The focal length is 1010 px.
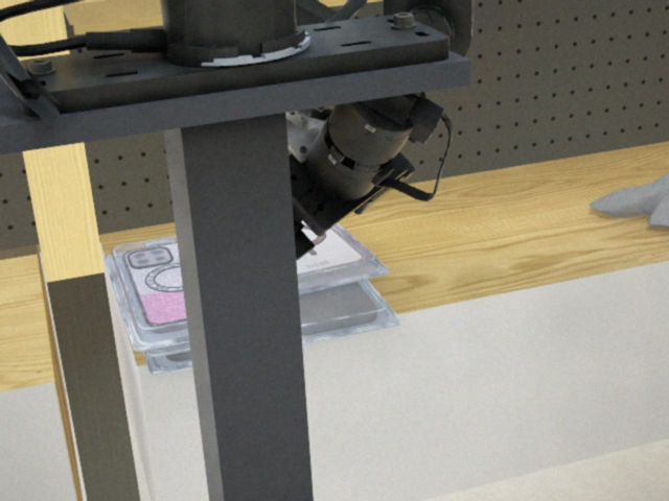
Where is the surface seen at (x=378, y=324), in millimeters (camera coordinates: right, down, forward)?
(37, 61, 832)

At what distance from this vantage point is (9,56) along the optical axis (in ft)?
1.37

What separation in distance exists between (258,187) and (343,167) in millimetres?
248

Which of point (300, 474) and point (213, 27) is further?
point (300, 474)

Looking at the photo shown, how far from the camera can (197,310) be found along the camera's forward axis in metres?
0.52

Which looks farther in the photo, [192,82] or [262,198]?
[262,198]

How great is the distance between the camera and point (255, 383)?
0.53 m

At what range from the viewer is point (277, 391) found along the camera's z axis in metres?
0.53

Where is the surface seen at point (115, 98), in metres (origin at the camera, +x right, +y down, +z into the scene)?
(-0.094, -0.065, 0.430)

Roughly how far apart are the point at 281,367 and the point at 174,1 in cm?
19.7

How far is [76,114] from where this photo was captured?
423 mm

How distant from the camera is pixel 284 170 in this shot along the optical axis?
488mm

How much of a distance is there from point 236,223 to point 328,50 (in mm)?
95

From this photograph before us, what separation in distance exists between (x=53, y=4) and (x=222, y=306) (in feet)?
0.55

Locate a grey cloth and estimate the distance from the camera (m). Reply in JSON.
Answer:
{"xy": [658, 203], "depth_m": 1.000}

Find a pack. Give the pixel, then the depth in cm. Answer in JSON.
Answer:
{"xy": [342, 316], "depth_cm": 82.5}

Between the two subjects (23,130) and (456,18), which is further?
(456,18)

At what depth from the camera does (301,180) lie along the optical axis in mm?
764

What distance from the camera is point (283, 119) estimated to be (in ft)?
1.57
